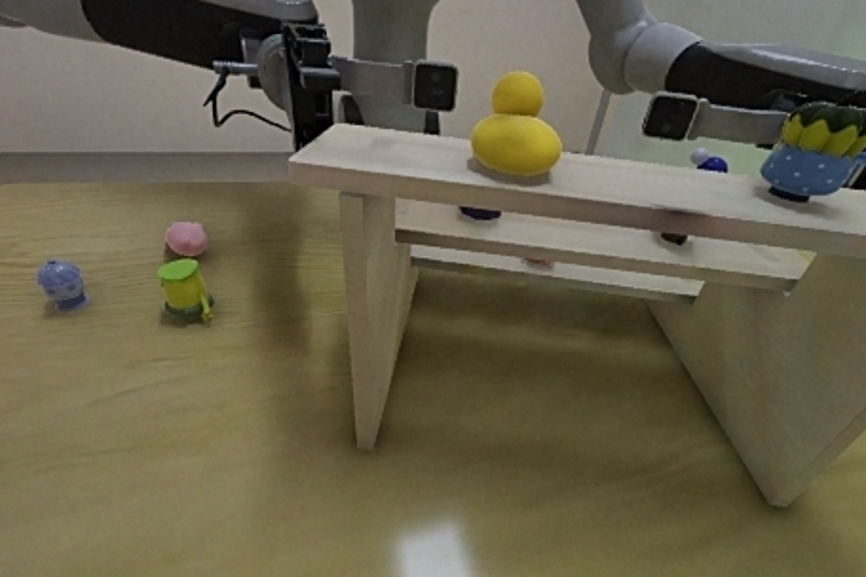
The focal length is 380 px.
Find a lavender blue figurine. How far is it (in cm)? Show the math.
Pixel: (57, 283)
Endpoints: (52, 258), (72, 311)
Apparent size = sqrt((72 - 52)^2 + (311 - 258)^2) = 57 px
Physical size ≈ 4.3 cm
Depth = focal length * physical size / apparent size = 380 * 4.3 / 57 = 28.7 cm
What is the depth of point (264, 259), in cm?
38.4
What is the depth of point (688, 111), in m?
0.367
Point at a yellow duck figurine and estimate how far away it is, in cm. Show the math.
Pixel: (538, 152)
Endpoints: (494, 85), (527, 176)
Apparent size = sqrt((527 - 494)^2 + (176 - 85)^2) = 97 px
Physical size ≈ 3.9 cm
Depth = focal length * physical size / apparent size = 380 * 3.9 / 97 = 15.3 cm
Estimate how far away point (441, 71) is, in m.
0.349
